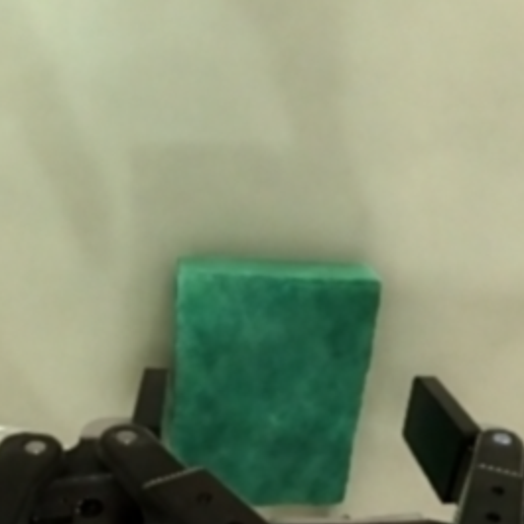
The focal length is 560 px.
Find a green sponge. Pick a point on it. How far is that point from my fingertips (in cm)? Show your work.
Where the fingertips would meet: at (288, 390), depth: about 16.9 cm
Green sponge: at (270, 322), depth: about 15.8 cm
Ahead = object depth - fingertip depth = 15.8 - 16.9 = -1.1 cm
Right of the fingertips: about -0.7 cm
Down from the fingertips: about -2.1 cm
Total distance = sqrt(ahead^2 + right^2 + down^2) = sqrt((-1.1)^2 + (-0.7)^2 + (-2.1)^2) = 2.5 cm
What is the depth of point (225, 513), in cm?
8.5
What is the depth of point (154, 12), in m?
0.151
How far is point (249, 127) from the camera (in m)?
0.162
